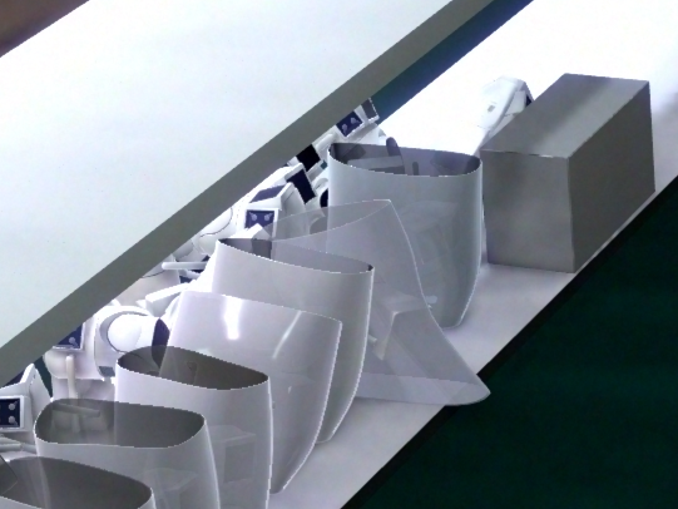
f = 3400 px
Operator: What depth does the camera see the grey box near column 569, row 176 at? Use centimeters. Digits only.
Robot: 461
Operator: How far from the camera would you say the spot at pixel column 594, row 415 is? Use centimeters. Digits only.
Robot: 432
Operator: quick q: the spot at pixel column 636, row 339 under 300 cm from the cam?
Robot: no
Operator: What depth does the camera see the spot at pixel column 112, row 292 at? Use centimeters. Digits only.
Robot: 349
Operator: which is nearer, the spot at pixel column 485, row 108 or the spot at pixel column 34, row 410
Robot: spot at pixel column 34, row 410
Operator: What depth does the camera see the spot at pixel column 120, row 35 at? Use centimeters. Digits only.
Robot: 412
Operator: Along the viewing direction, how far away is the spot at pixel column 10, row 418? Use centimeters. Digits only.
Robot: 409
